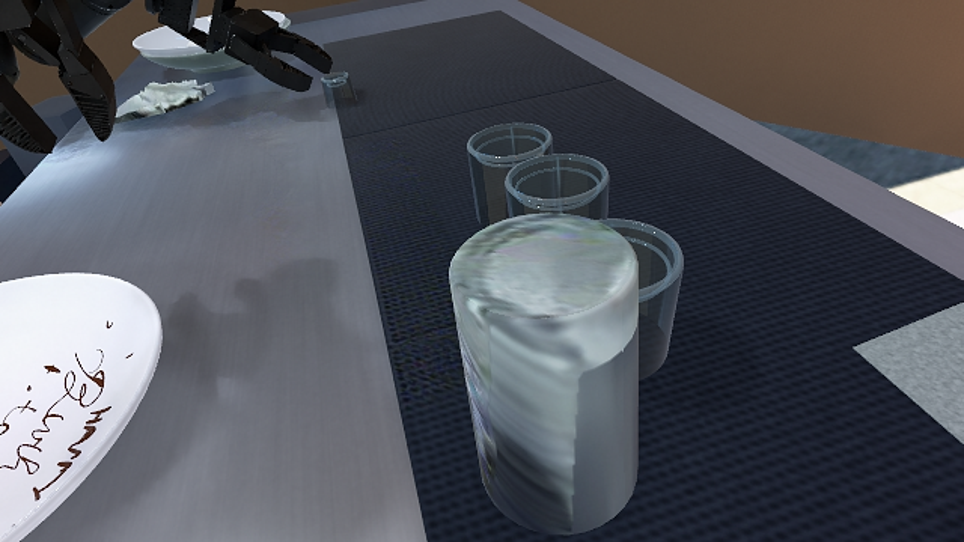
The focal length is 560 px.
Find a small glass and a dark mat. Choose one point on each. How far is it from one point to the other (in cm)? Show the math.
Small glass: at (333, 82), depth ≈ 87.1 cm
Dark mat: at (440, 83), depth ≈ 93.2 cm
Difference in the image plane ≈ 16.2 cm
Depth difference = 93.2 − 87.1 = 6.1 cm
Total distance = √(difference in the image plane² + depth difference²) = √(16.2² + 6.1²) = 17.3 cm
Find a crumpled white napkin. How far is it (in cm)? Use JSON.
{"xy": [166, 101], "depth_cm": 99.0}
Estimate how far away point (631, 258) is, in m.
0.244
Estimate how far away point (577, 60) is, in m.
0.943
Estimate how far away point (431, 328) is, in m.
0.440
